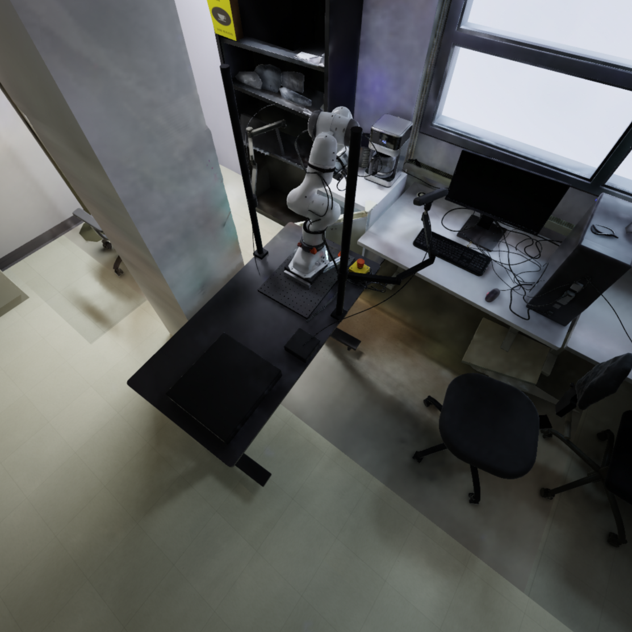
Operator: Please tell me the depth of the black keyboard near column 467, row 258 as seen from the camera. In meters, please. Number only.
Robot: 2.15
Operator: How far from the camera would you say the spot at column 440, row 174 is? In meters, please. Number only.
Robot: 2.39
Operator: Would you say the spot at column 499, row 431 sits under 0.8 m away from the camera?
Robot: no
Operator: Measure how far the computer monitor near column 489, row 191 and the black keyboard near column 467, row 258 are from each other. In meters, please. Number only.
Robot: 0.39
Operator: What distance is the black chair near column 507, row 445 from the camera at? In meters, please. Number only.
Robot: 1.81
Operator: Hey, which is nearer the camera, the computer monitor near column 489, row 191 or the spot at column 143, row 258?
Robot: spot at column 143, row 258
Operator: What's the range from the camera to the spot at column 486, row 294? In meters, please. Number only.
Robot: 2.03
